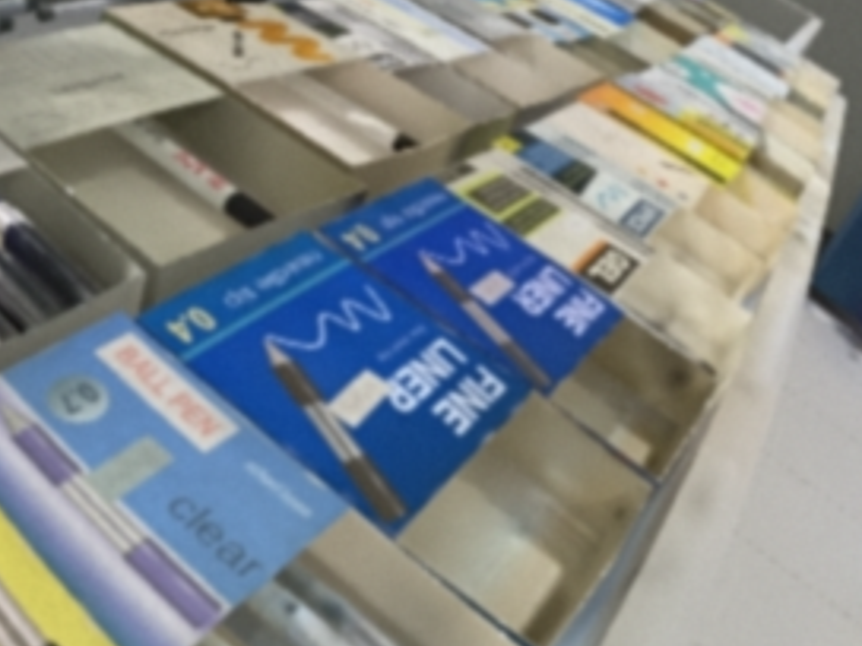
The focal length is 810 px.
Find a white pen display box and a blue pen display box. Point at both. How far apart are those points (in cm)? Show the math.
White pen display box: pixel (213, 52), depth ≈ 34.6 cm
Blue pen display box: pixel (549, 511), depth ≈ 24.5 cm
Difference in the image plane ≈ 21.5 cm
Depth difference = 34.6 - 24.5 = 10.1 cm
Distance = sqrt(difference in the image plane^2 + depth difference^2) = sqrt(21.5^2 + 10.1^2) = 23.8 cm
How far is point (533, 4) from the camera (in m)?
0.642
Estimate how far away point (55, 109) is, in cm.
27.9
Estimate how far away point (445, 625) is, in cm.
18.7
